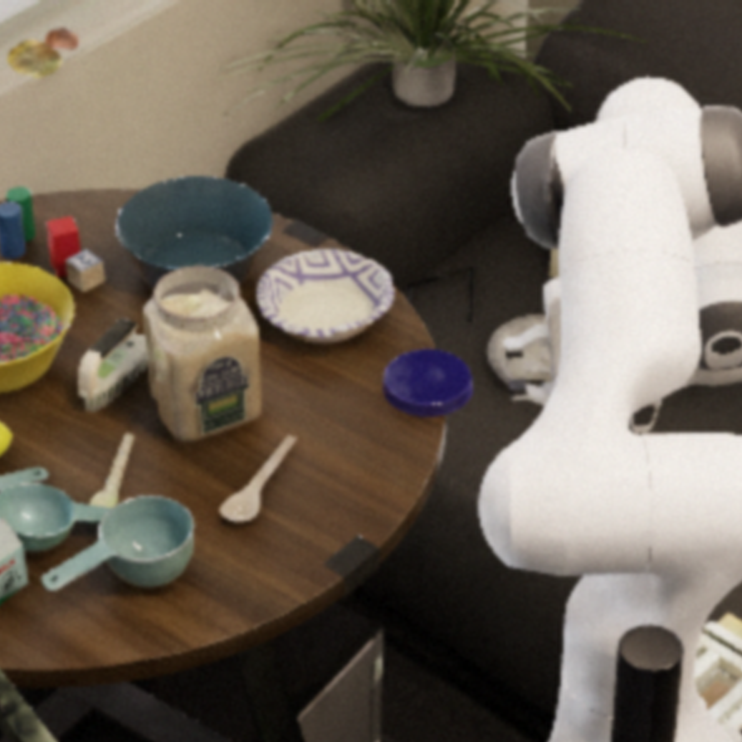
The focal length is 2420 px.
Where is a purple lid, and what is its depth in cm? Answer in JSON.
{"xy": [441, 393], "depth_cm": 252.7}
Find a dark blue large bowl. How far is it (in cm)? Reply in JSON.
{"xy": [227, 207], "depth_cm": 274.9}
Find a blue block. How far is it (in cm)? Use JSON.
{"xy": [8, 242], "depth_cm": 273.1}
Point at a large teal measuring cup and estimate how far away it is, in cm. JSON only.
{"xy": [162, 539], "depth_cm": 237.8}
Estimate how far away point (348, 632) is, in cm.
291.7
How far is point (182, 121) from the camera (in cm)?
364.7
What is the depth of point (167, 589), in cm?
233.9
